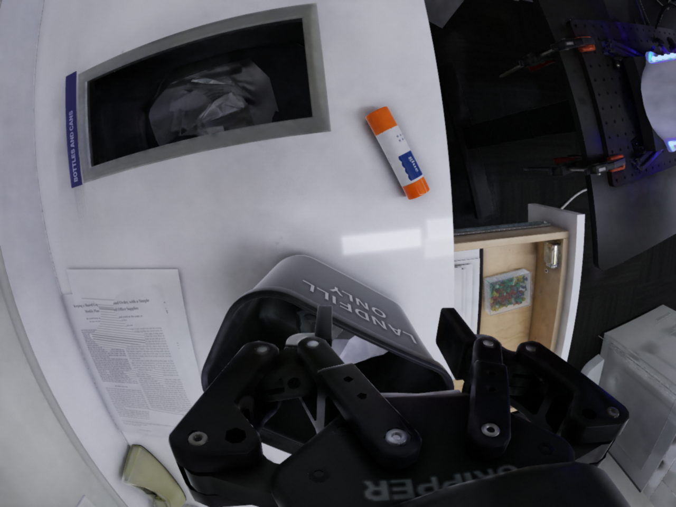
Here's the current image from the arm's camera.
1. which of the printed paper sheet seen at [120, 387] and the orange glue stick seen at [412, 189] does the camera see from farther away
The printed paper sheet is the farther one.
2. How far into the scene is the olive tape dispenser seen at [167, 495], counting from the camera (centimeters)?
Looks like 45.6 centimeters.
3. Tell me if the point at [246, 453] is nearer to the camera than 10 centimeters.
yes
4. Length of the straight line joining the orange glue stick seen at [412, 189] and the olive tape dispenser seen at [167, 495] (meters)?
Best guess: 0.698 meters.
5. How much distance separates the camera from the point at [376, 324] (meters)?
It's about 0.261 meters away.
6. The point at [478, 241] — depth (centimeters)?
I'd estimate 45.0 centimeters.
